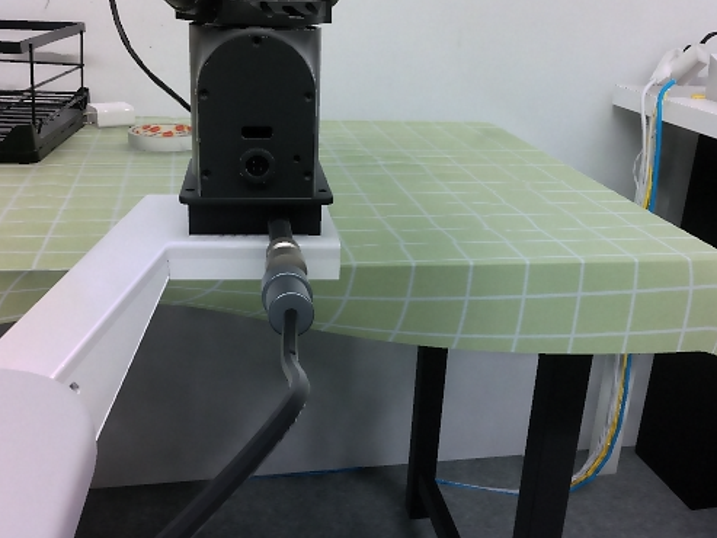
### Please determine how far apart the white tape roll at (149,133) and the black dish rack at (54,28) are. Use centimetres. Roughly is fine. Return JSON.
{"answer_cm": 23}

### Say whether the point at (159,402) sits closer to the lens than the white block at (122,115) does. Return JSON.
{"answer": false}

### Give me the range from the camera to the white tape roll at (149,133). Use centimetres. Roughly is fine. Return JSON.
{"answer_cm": 100}

